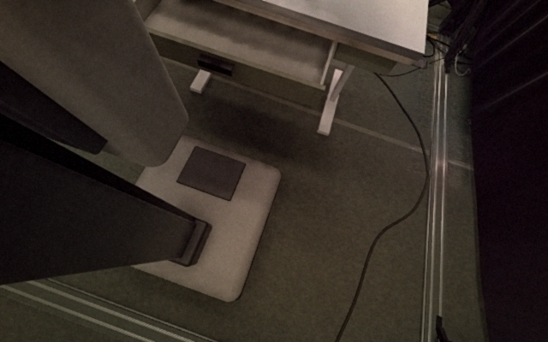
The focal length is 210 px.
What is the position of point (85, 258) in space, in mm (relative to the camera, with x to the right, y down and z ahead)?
(-211, 98, 237)

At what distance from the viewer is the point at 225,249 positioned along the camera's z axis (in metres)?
0.676

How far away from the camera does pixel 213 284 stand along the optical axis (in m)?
0.640

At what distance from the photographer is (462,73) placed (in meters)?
1.339

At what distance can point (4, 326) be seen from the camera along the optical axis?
711mm

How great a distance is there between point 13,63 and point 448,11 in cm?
228.8

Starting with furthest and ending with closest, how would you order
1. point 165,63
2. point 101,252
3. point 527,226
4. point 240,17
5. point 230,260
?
1. point 165,63
2. point 527,226
3. point 230,260
4. point 240,17
5. point 101,252

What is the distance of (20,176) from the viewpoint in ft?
0.495

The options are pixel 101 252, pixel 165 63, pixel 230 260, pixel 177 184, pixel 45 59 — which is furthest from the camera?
pixel 165 63

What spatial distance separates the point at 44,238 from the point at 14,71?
14.0cm

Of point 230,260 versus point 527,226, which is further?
point 527,226

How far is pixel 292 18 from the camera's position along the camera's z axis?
0.446 meters

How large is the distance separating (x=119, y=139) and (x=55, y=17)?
0.339 feet

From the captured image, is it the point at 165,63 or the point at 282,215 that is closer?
the point at 282,215

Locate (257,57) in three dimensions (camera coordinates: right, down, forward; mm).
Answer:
(-39, -263, 492)

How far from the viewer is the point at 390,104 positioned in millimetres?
1196

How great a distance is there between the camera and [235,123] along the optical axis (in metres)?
1.057

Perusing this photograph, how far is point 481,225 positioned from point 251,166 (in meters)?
1.059

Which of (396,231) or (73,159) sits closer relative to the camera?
(73,159)

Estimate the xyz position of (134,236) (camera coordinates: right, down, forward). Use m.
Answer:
(-0.209, 0.098, 0.317)

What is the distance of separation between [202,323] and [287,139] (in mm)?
831

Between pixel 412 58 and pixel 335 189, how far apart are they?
63.7cm

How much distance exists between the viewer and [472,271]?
36.54 inches
